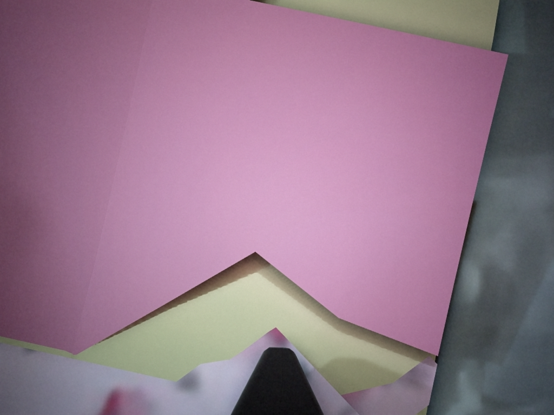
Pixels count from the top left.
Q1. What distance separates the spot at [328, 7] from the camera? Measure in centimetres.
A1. 12.6

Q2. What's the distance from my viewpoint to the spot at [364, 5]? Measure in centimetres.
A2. 12.6

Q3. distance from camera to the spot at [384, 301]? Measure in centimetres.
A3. 11.5

